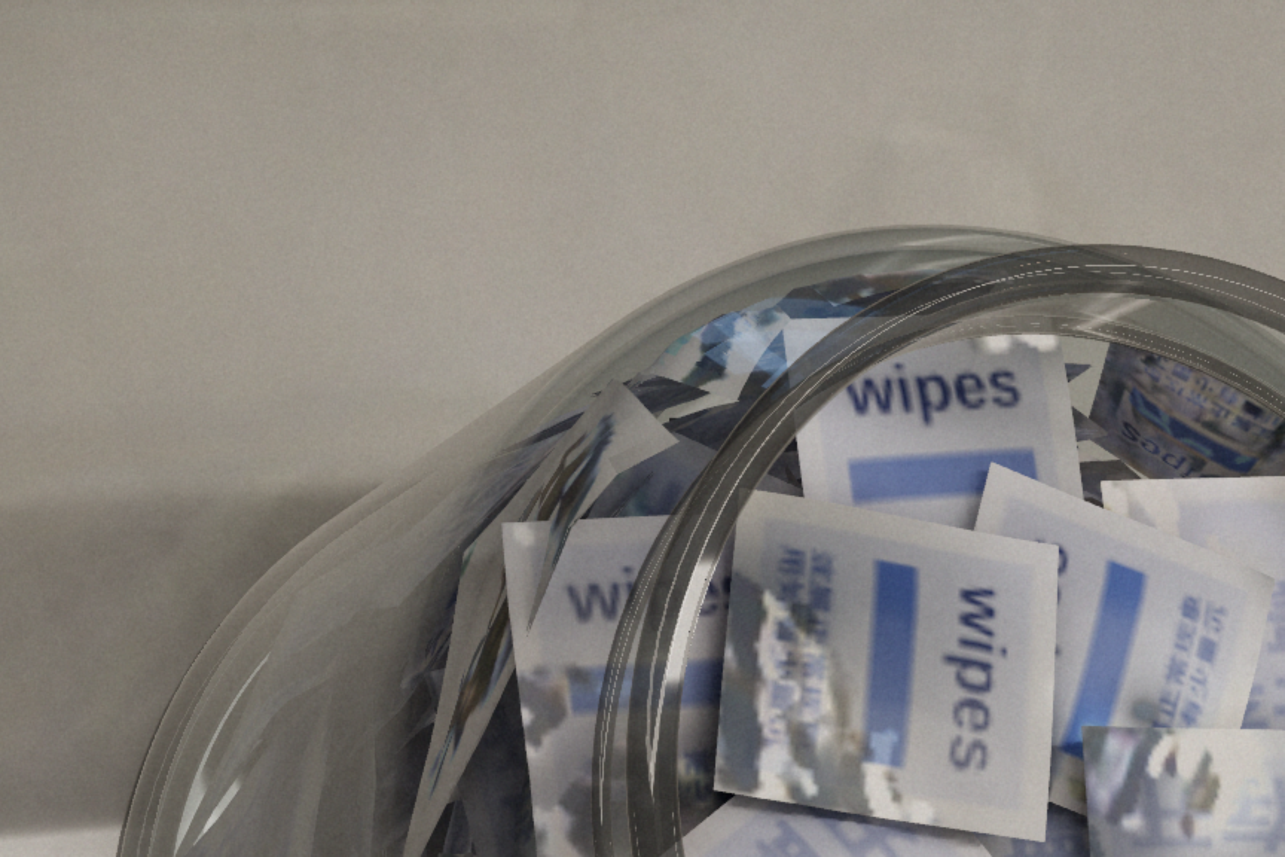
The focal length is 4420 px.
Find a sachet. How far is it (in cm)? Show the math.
Location: (916, 628)
Endpoints: (725, 640), (1052, 688)
Apparent span = sqrt((1052 - 725)^2 + (688 - 640)^2) = 331 px
True span ≈ 5.6 cm
Depth = focal length * true span / apparent span = 4420 * 5.6 / 331 = 74.8 cm
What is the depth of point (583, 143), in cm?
95.0
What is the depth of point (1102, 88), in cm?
99.6
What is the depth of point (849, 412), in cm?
74.6
